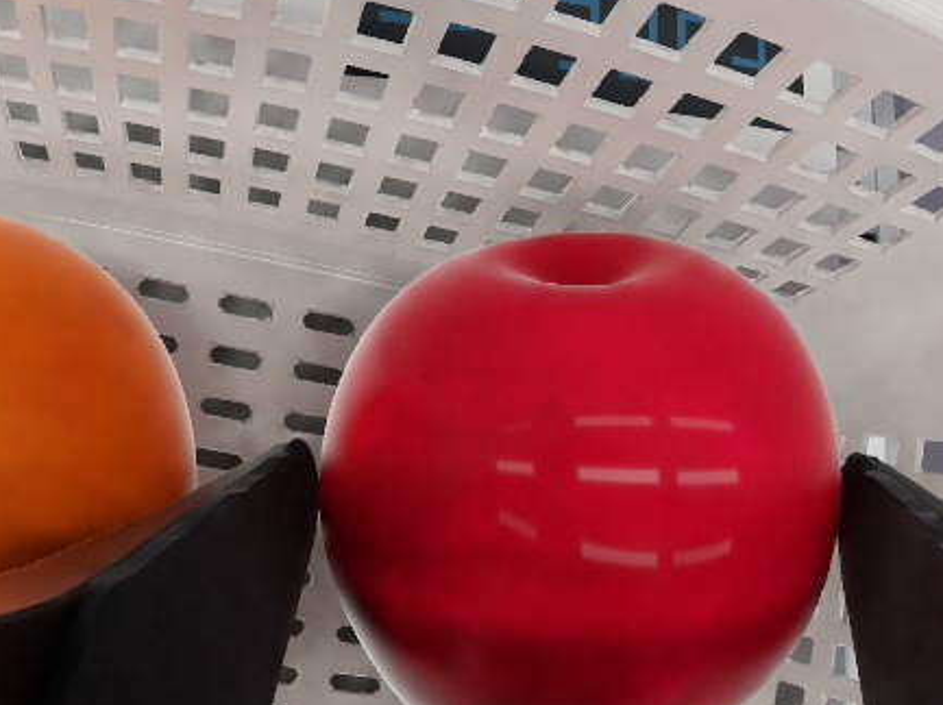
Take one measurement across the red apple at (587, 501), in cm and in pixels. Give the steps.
True span ≈ 6.9 cm
Endpoints: (317, 501), (840, 501)
Span in the image = 840 - 317 = 523 px
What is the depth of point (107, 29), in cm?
10.9
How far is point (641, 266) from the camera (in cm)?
12.8
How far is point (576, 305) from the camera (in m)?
0.112
